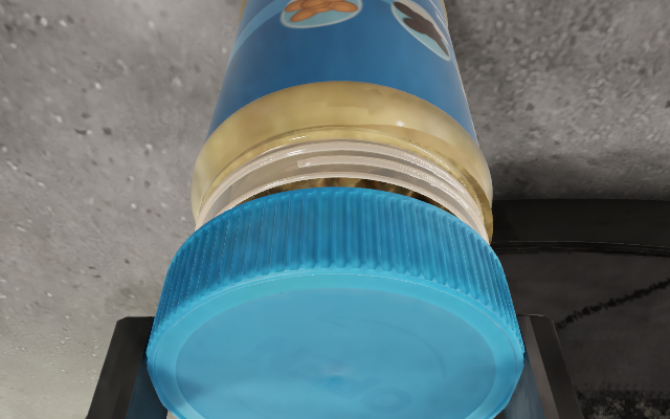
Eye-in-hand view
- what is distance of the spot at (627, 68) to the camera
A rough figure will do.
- The depth is 23cm.
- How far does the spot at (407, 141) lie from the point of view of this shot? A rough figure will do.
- Roughly 12cm.
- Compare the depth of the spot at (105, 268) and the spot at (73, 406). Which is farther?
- The spot at (73, 406) is further away.
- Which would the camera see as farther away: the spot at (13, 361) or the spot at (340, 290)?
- Farther: the spot at (13, 361)
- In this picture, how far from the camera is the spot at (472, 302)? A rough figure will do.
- Maybe 9cm.
